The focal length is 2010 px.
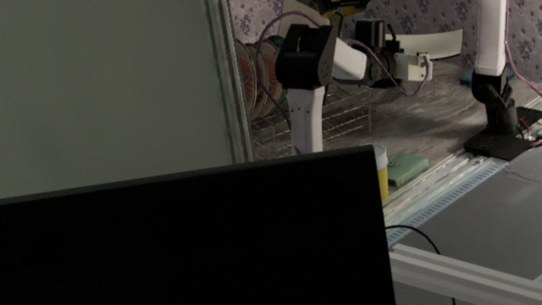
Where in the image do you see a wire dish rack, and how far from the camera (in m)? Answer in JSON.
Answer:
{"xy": [369, 91], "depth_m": 4.286}

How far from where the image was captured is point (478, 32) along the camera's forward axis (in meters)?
4.137

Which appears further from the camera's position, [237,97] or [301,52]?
[301,52]

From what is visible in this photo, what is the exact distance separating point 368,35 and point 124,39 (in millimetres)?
729

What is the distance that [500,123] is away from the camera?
13.812 ft

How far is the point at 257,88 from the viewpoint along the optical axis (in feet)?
14.540

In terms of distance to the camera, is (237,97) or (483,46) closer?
(237,97)

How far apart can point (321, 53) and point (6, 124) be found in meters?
0.618

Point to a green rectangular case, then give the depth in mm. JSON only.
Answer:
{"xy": [401, 169], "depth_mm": 4147}

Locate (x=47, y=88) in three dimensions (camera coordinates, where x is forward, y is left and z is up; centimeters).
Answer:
(368.5, 41.1, 11.7)

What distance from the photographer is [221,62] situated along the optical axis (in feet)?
10.644

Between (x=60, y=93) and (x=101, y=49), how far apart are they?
0.185m

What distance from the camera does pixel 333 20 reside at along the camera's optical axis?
442.6 centimetres

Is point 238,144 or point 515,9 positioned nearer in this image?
point 238,144

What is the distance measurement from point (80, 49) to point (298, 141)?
48.4 centimetres

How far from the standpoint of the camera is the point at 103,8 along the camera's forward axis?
3.459m

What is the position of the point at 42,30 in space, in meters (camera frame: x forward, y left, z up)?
(3.615, 0.411, 0.220)

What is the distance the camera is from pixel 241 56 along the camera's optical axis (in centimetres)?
442.3

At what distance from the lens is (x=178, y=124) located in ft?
11.330
